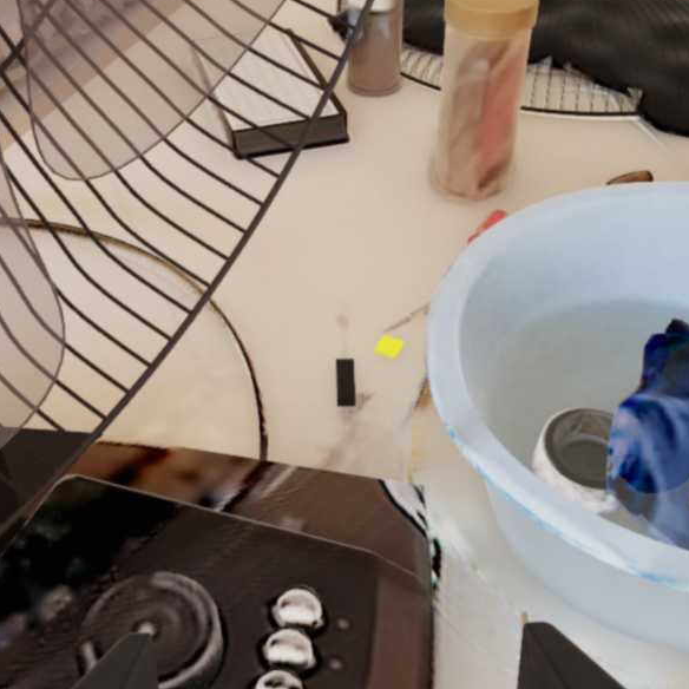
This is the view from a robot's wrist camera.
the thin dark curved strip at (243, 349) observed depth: 57.7 cm
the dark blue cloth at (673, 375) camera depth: 46.0 cm
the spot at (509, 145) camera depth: 70.5 cm
